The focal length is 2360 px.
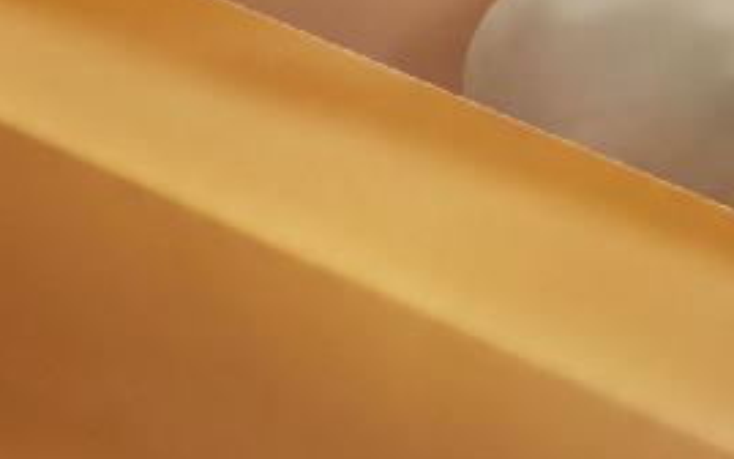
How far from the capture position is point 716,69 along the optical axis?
0.741ft

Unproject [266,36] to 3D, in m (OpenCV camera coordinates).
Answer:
(-0.008, -0.014, 0.178)

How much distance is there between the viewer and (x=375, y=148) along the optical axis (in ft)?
0.559

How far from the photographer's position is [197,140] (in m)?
0.172

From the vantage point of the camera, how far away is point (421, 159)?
170 millimetres

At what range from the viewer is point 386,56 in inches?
10.23

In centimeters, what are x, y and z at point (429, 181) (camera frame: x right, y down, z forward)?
(0.4, -0.3, 16.8)

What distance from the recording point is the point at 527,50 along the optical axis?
231 millimetres

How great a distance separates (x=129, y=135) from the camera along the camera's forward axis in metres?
0.173

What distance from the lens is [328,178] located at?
0.555ft

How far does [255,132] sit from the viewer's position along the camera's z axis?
17.2cm

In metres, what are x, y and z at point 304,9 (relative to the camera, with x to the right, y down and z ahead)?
(-0.007, -0.025, 0.266)
